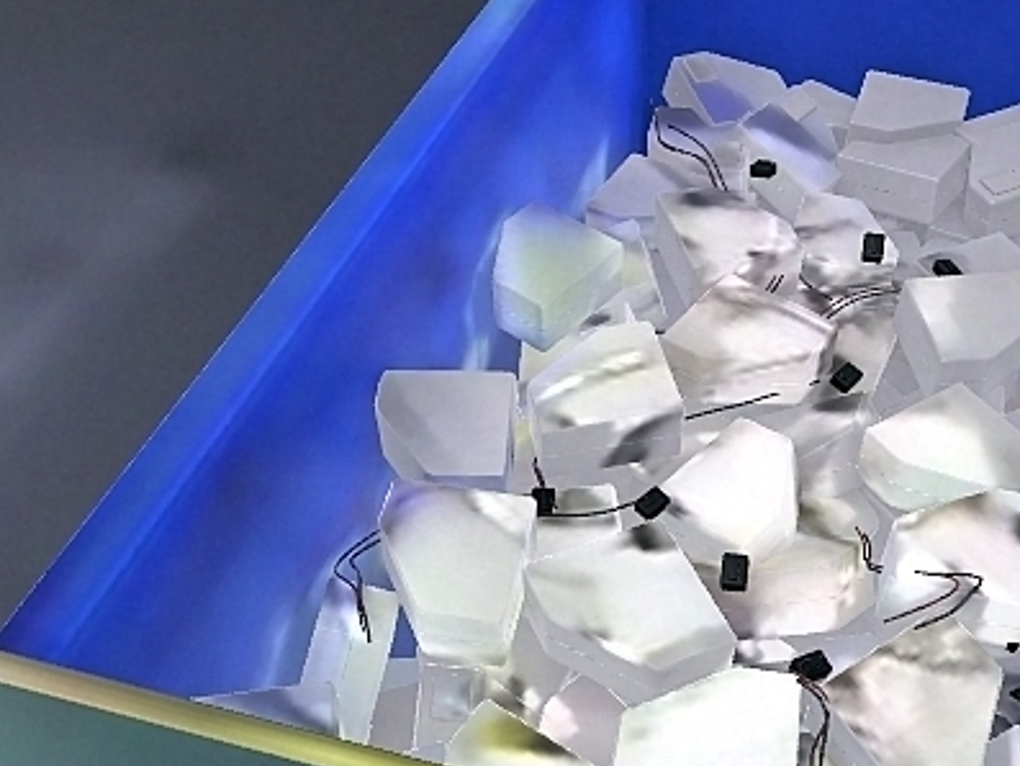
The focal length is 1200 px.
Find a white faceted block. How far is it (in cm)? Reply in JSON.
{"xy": [589, 592], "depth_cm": 35.6}
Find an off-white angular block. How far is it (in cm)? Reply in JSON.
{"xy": [931, 733], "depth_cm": 33.6}
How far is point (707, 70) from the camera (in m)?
0.593
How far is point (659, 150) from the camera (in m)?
0.579
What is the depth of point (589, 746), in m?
0.392
